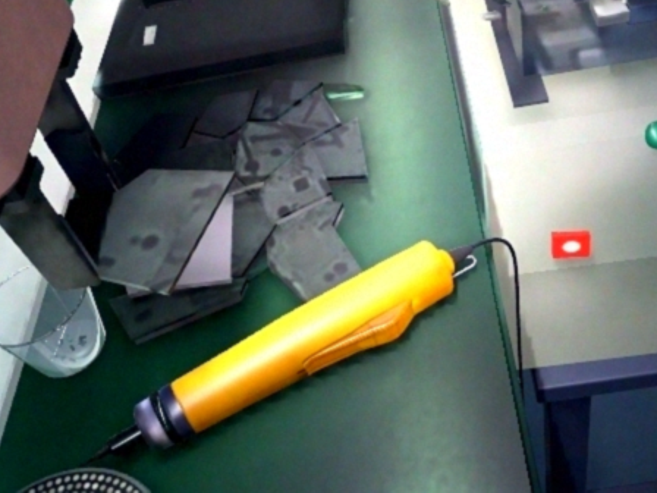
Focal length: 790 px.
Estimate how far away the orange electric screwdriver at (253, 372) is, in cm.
43.2
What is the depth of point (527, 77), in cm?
60.6
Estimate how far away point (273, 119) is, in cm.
59.6
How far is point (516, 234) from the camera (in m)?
0.603
